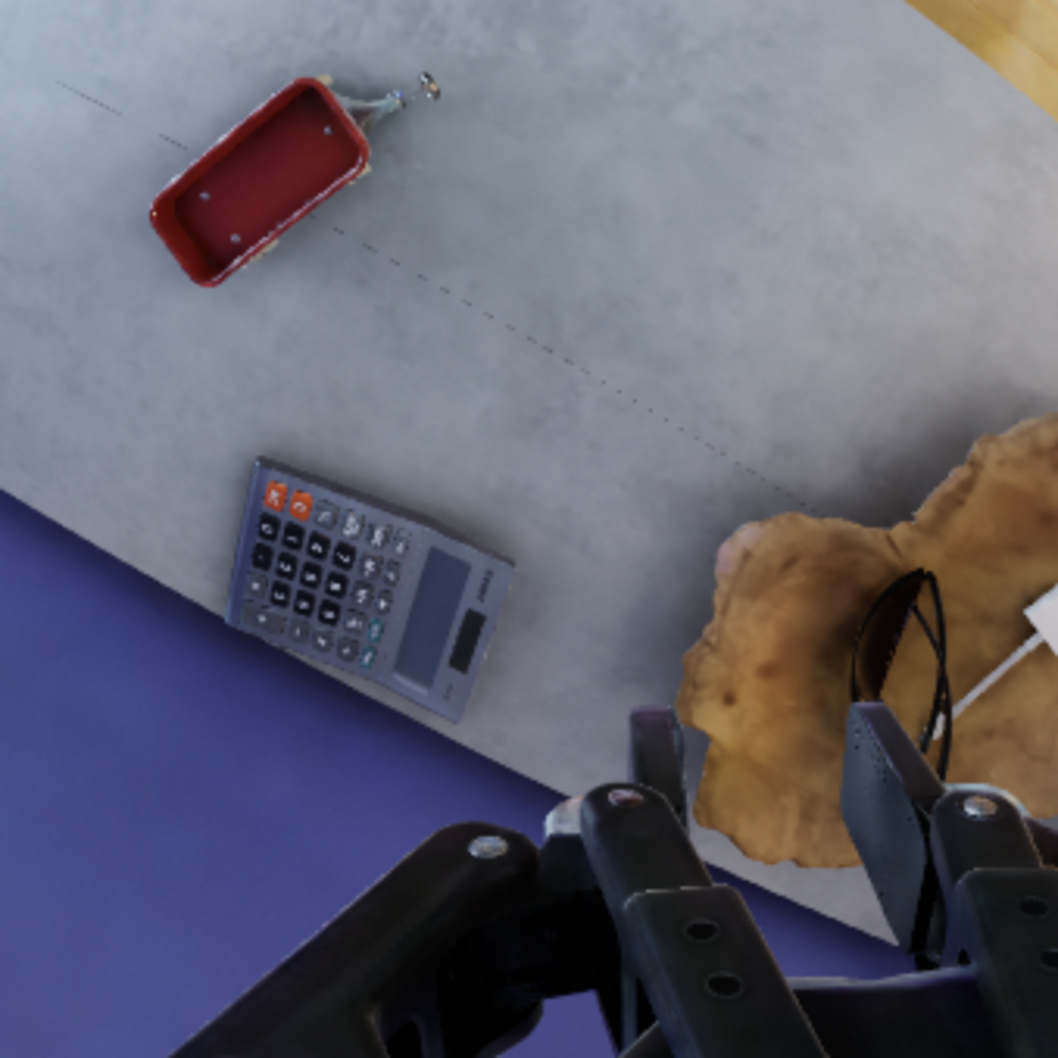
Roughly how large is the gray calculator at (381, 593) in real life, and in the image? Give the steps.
Physical size: about 14.0 cm
Opposite edges: (240, 532), (489, 640)
Size in the image = sqrt((489 - 240)^2 + (640 - 532)^2) = 271 px
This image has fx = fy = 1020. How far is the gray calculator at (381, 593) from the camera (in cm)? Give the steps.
Distance = focal length * physical size / size in the image = 1020 * 14.0 / 271 = 52.7 cm
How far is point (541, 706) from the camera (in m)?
0.554
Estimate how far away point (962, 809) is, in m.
0.125
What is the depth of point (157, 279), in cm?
44.1
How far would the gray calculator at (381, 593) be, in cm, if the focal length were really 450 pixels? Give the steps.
Distance = focal length * physical size / size in the image = 450 * 14.0 / 271 = 23.2 cm
